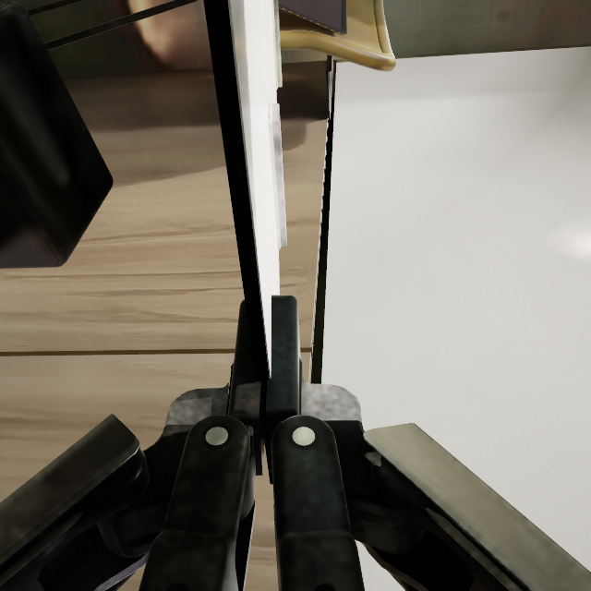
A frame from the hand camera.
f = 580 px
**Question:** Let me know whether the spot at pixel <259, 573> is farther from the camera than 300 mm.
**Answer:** yes

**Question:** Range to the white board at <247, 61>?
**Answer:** It's 92 mm away.

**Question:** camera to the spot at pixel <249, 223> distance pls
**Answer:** 91 mm or so.

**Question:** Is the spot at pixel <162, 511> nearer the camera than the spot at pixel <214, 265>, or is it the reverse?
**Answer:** Closer: the spot at pixel <162, 511>

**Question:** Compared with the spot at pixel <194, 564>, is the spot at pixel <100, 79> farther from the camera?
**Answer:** yes

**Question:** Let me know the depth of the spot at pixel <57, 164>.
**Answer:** Close to 86 mm.

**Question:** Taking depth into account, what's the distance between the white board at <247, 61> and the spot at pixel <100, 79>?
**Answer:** Just about 1372 mm.

